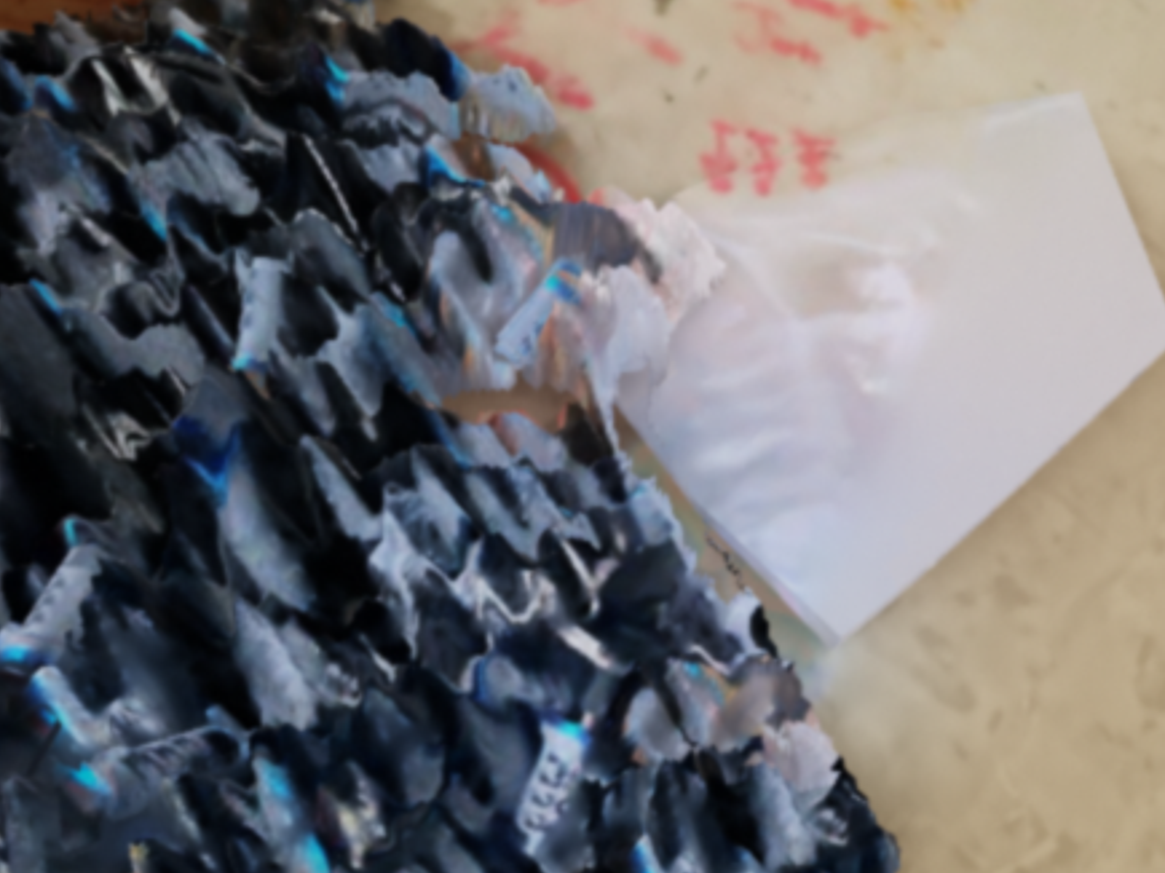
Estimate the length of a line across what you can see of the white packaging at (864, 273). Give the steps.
Physical size ~ 12.9 cm
Opposite edges: (764, 161), (1039, 470)
Apparent size = sqrt((1039 - 764)**2 + (470 - 161)**2) = 414 px
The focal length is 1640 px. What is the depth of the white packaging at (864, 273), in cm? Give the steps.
Depth = focal length * physical size / apparent size = 1640 * 12.9 / 414 = 51.1 cm
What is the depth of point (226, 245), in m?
0.442
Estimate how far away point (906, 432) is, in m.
0.487
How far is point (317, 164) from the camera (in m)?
0.452
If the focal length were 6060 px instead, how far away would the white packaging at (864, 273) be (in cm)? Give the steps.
Depth = focal length * physical size / apparent size = 6060 * 12.9 / 414 = 188.8 cm
